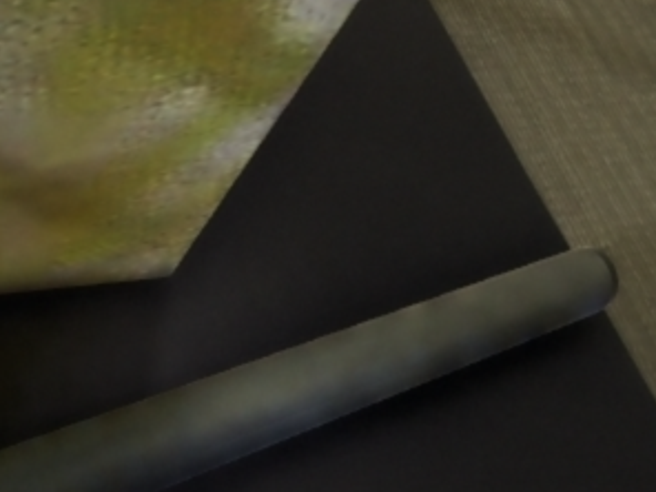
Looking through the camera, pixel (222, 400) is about 13 cm away.
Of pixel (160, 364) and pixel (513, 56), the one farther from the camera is pixel (513, 56).
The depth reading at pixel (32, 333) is 14 cm.
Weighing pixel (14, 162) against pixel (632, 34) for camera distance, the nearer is pixel (14, 162).
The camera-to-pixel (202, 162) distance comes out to 13 cm.
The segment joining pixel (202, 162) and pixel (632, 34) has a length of 150 cm.
